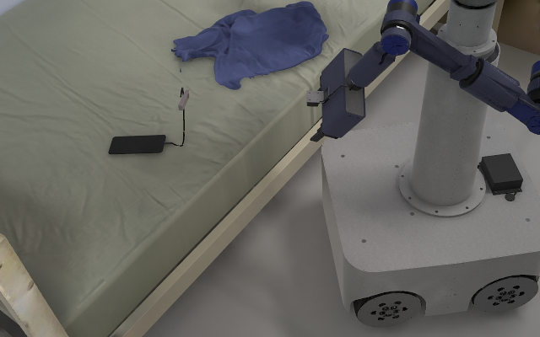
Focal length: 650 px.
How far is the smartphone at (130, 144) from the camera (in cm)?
188.9
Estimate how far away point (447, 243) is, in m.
1.776
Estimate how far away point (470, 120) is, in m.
1.621
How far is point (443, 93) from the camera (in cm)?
157.9
